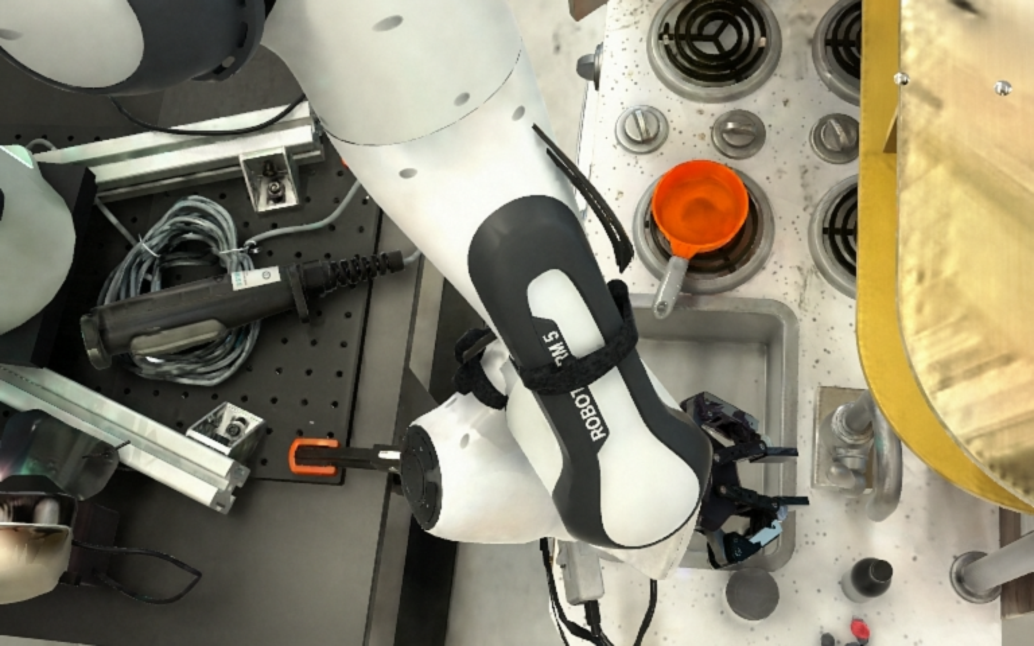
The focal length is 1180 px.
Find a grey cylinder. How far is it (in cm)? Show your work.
Pixel: (749, 595)
Endpoints: (731, 576), (769, 614)
Span in pixels = sqrt((769 - 731)^2 + (614 - 576)^2) = 54 px
Physical span: about 4.2 cm
Depth = focal length * physical span / span in pixels = 1180 * 4.2 / 54 = 91.8 cm
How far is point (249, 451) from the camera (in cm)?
93.6
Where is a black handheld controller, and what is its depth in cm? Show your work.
Pixel: (121, 331)
Endpoints: (180, 199), (259, 329)
Span in pixels = sqrt((259 - 180)^2 + (329 - 199)^2) = 152 px
Physical span: about 13.0 cm
Depth = focal length * physical span / span in pixels = 1180 * 13.0 / 152 = 100.9 cm
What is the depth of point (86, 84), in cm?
48.6
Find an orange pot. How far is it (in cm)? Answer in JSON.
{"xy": [692, 209], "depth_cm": 112.4}
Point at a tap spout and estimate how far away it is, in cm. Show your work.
Pixel: (886, 464)
Endpoints: (864, 391), (891, 513)
Span in pixels = sqrt((891 - 864)^2 + (513 - 391)^2) = 125 px
Physical span: about 9.4 cm
Depth = focal length * physical span / span in pixels = 1180 * 9.4 / 125 = 88.7 cm
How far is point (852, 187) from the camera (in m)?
1.127
